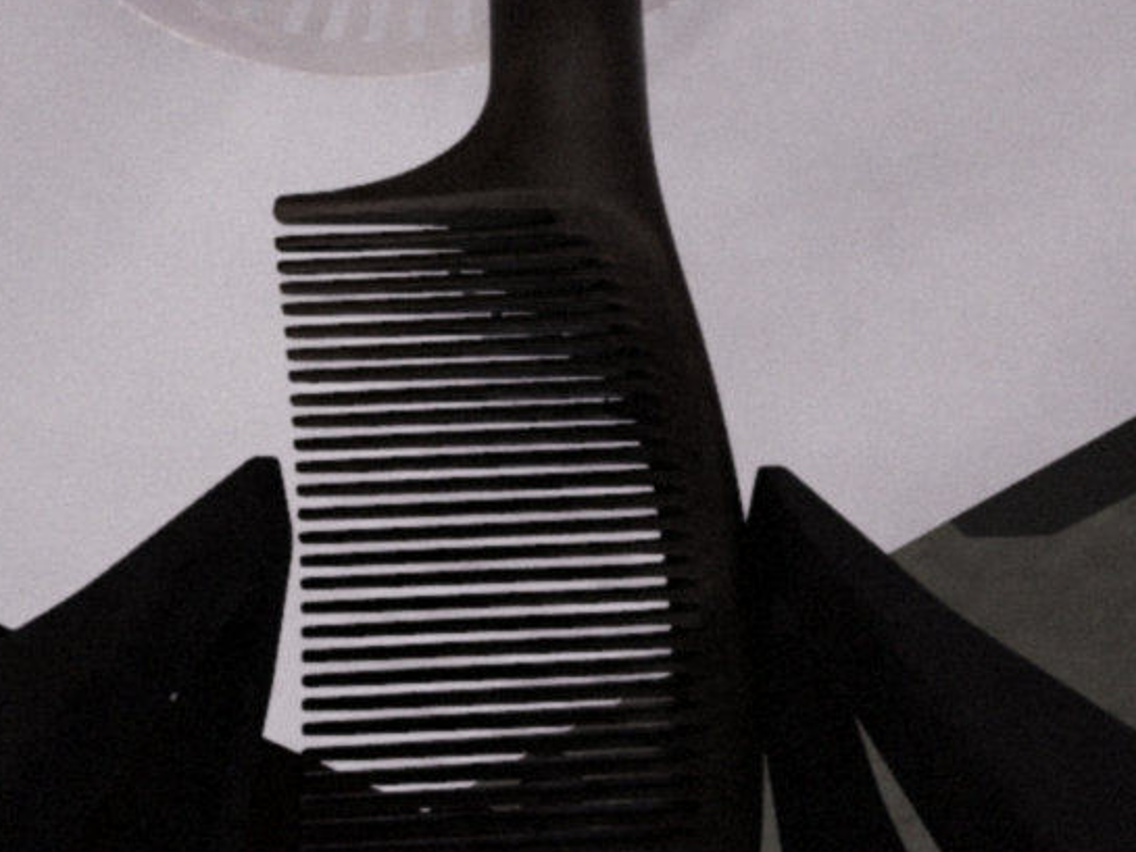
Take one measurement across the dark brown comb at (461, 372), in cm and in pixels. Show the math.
Actual size ~ 4.9 cm
Edge pixels: (288, 374), (712, 370)
Size in pixels = sqrt((712 - 288)**2 + (374 - 370)**2) = 424 px
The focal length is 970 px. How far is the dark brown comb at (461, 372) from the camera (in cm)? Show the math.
Depth = focal length * actual size / size in pixels = 970 * 4.9 / 424 = 11.2 cm
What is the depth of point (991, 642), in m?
0.07
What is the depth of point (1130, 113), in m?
0.26
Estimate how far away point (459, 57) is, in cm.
15.0
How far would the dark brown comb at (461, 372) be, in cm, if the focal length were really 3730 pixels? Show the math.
Depth = focal length * actual size / size in pixels = 3730 * 4.9 / 424 = 43.1 cm
